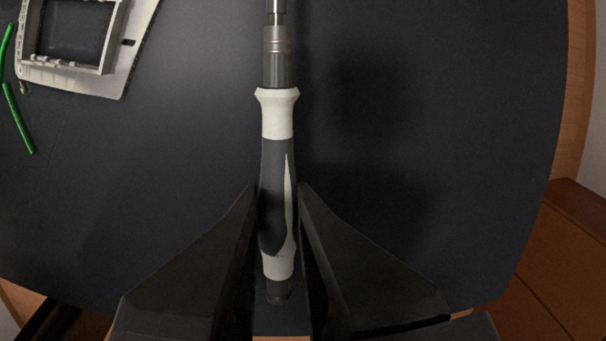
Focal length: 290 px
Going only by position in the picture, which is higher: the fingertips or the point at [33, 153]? the point at [33, 153]
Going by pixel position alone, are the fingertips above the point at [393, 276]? yes
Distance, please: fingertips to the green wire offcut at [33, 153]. 16.9cm
